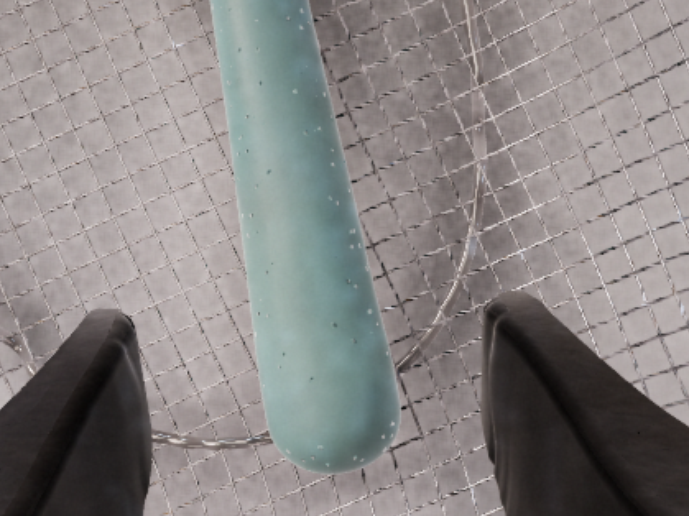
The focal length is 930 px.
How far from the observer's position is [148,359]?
7.59 inches

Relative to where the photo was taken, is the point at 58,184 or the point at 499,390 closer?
the point at 499,390

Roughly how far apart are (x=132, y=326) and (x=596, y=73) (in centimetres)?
11.5

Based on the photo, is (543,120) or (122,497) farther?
(543,120)

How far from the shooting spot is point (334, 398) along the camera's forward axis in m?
0.16

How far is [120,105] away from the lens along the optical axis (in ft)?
0.63

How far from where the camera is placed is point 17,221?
192 mm

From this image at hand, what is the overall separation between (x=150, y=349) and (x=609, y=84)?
0.357 ft

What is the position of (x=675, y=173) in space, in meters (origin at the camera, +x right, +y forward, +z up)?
(0.068, 0.192, 0.017)

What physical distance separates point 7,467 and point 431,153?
4.85 inches

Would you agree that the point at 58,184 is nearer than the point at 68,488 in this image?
No

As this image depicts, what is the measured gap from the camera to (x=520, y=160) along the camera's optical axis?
19.1 cm

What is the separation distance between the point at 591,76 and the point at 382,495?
0.317 ft

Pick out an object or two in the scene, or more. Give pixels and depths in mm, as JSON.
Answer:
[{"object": "green peeler", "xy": [321, 263], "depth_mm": 157}]

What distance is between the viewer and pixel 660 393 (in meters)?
0.19

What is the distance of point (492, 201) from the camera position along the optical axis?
0.19 m

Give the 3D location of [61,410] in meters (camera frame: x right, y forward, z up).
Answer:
(-0.029, 0.096, -0.016)

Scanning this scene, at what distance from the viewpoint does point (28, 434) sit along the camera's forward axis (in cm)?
9.2
